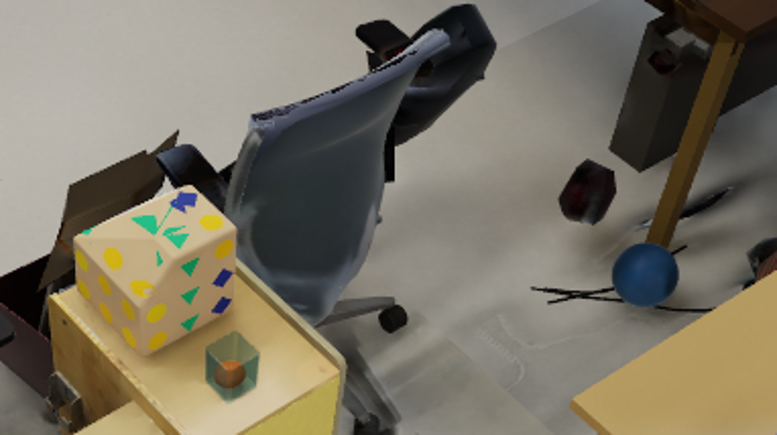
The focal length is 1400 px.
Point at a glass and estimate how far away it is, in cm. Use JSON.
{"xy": [232, 342], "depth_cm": 204.5}
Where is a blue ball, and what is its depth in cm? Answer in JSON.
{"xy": [655, 275], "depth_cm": 343.1}
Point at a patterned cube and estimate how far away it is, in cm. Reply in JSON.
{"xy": [141, 291], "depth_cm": 200.0}
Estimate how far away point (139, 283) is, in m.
2.005
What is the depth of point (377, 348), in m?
3.450
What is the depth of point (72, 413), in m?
2.255
